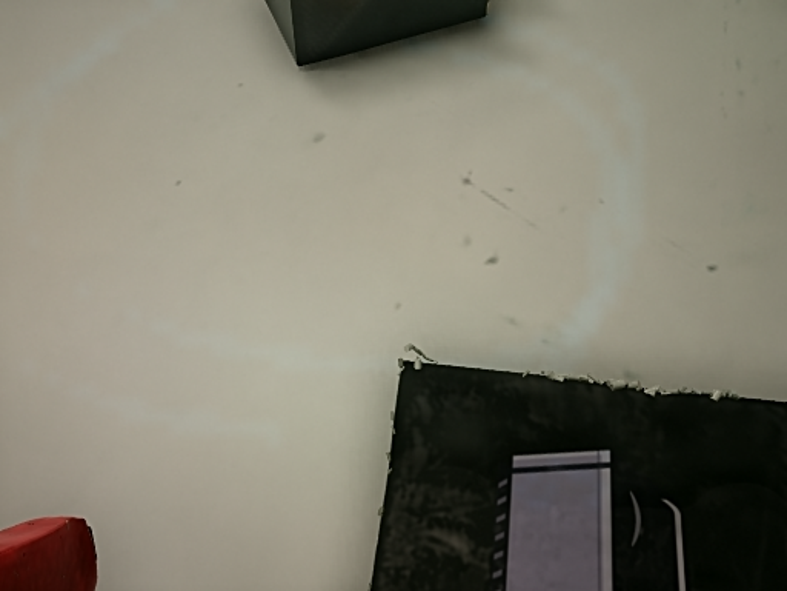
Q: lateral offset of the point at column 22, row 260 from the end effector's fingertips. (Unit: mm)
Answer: Left by 78 millimetres
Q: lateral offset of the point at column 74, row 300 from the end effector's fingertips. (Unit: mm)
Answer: Left by 66 millimetres
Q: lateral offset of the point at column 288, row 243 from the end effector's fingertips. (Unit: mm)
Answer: Left by 28 millimetres
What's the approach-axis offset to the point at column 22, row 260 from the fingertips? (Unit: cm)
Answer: 8.4 centimetres
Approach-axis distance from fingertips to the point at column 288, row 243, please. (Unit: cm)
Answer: 8.8 centimetres
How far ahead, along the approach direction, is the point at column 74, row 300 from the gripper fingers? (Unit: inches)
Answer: 3.0 inches
